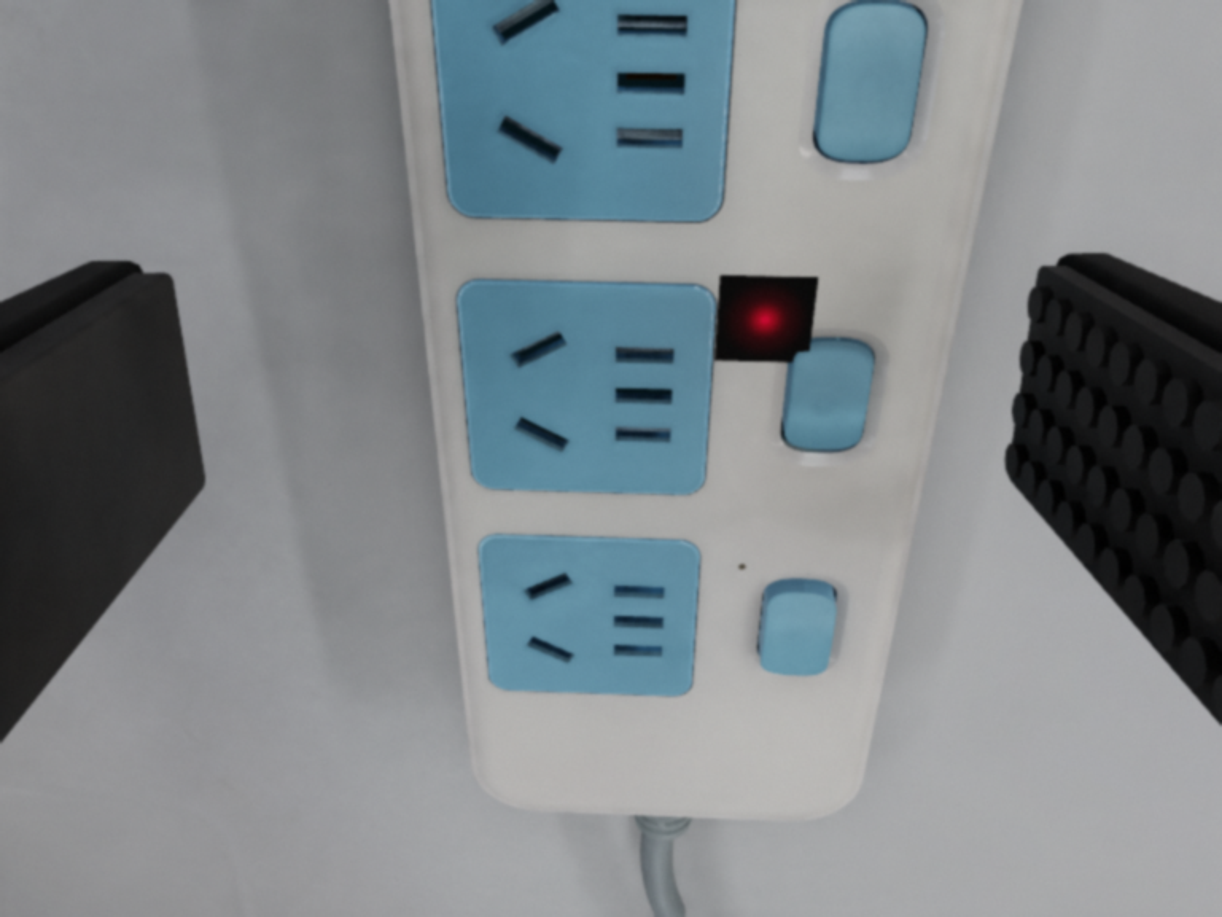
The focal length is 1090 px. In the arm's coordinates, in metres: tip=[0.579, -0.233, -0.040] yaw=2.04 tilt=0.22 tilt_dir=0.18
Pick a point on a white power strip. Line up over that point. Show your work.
White power strip: pixel (642, 220)
Spot straight below the gripper: (615, 219)
Gap right in the image ≈ 0.003 m
Gap up in the image ≈ 0.000 m
Image right, in the arm's axes = (cos(yaw), sin(yaw)) = (cos(2.04), sin(2.04)) = (-0.452, 0.892)
Image up, in the arm's axes = (-sin(yaw), cos(yaw)) = (-0.892, -0.452)
Move = gap right * image right + gap up * image up = 0.003 * (-0.452, 0.892) + 0.000 * (-0.892, -0.452) = (-0.001, 0.003) m
Target = tip + move = (0.579, -0.233) + (-0.001, 0.003) = (0.578, -0.230) m
Length of the move = sqrt((-0.001)^2 + 0.003^2) = 0.003 m
Lined up to begin with (within 0.02 m)? 0.003 < 0.02, so yes
